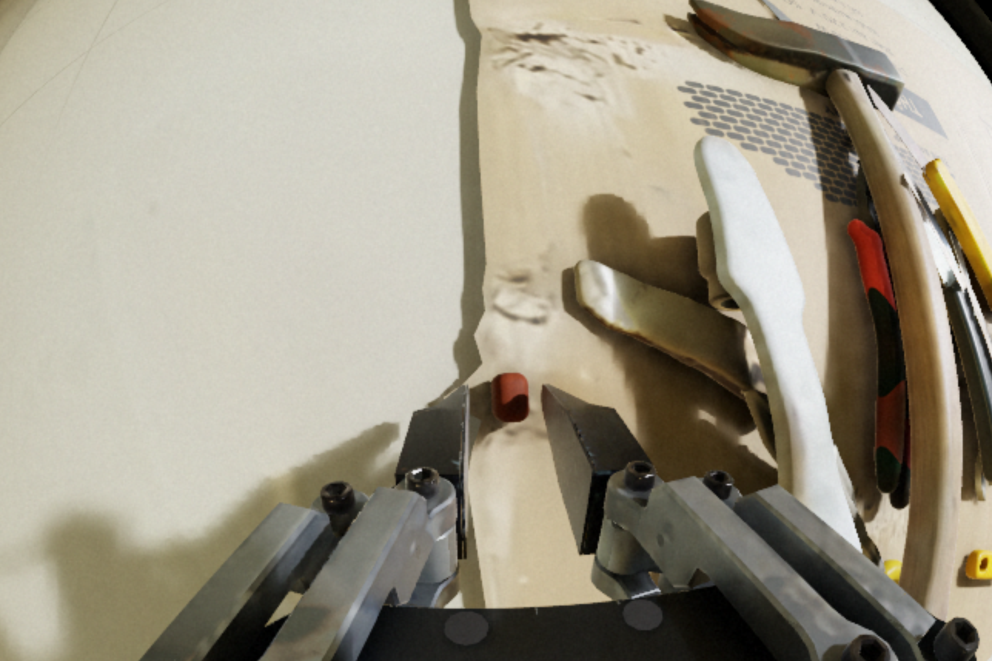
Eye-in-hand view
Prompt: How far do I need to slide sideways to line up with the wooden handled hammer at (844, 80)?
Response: Right: 0.213 metres.

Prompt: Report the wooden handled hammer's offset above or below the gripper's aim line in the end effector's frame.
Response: Up: 0.167 metres.

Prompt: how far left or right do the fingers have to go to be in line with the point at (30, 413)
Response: Left: 0.270 metres.

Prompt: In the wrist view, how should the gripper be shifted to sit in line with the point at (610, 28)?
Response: Right: 0.065 metres, then up: 0.169 metres.

